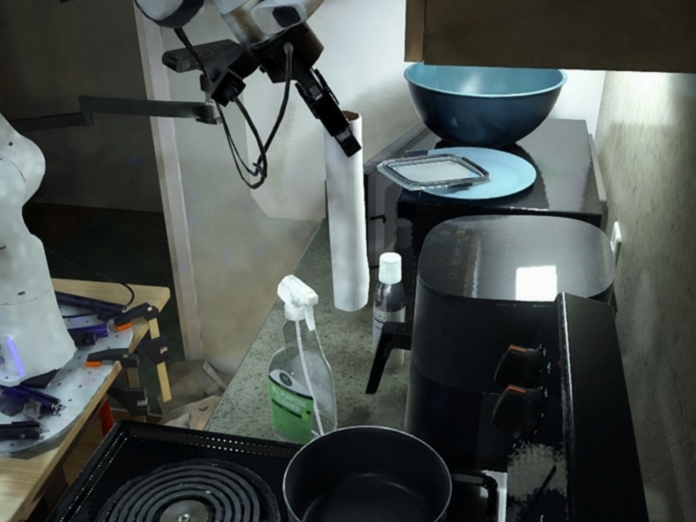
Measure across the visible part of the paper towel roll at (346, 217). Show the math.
Actual span ≈ 4.9 cm
Endpoints: (328, 219), (364, 216)
Span in pixels = √((364 - 328)² + (219 - 216)²) = 36 px
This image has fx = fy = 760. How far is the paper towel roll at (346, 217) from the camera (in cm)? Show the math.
Distance from the camera = focal length · actual span / span in pixels = 760 · 4.9 / 36 = 103.4 cm
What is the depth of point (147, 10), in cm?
88.3
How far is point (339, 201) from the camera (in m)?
1.006
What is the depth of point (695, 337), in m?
0.679
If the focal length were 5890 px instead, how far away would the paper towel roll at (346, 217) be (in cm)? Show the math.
Distance from the camera = focal length · actual span / span in pixels = 5890 · 4.9 / 36 = 801.7 cm
